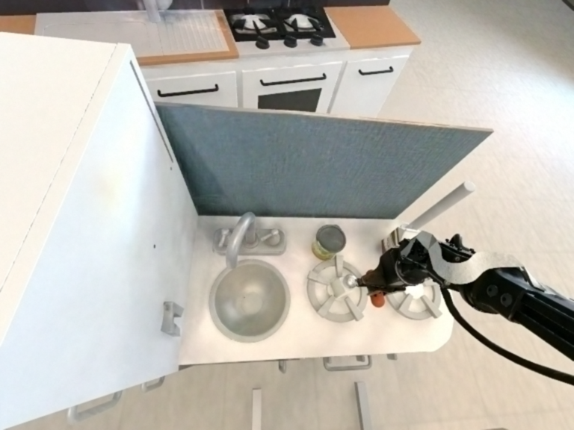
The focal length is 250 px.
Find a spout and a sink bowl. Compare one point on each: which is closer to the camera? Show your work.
Spout: at (246, 228), depth ≈ 40.7 cm
Sink bowl: at (237, 310), depth ≈ 54.7 cm
Compare the depths: 40.7 < 54.7
Closer to the camera: spout
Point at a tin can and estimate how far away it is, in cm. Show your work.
Pixel: (330, 244)
Edges: (314, 255), (340, 229)
Apparent size = sqrt((340 - 314)^2 + (255 - 229)^2) = 37 px
True size ≈ 8.2 cm
Depth = focal length * true size / apparent size = 250 * 8.2 / 37 = 55.4 cm
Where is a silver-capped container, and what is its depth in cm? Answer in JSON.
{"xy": [347, 287], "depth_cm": 46.8}
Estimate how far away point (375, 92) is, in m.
1.172
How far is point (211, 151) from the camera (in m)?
0.396
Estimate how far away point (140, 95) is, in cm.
27.7
